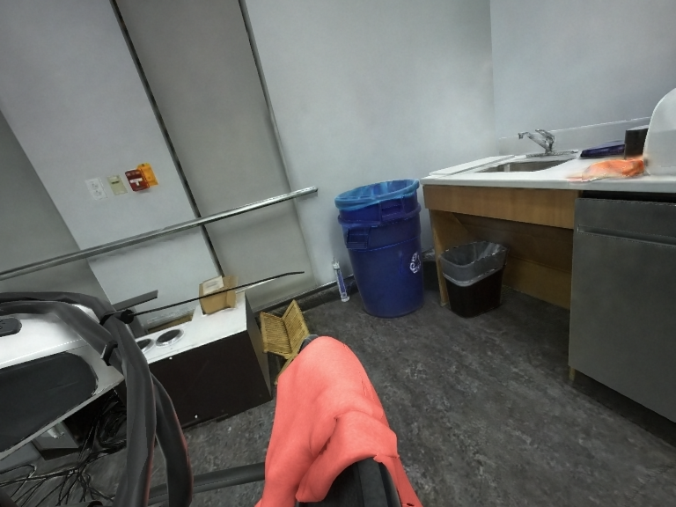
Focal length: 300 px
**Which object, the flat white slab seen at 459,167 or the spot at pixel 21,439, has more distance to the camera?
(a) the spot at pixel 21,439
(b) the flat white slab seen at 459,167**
b

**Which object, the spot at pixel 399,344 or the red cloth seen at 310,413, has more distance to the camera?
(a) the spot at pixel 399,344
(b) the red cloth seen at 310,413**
a

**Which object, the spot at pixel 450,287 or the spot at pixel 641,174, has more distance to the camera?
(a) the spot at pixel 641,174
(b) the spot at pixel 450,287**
b

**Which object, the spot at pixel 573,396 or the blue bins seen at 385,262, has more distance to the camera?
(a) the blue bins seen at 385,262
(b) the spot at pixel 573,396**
a

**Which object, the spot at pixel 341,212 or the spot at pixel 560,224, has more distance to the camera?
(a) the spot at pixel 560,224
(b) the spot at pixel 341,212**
b

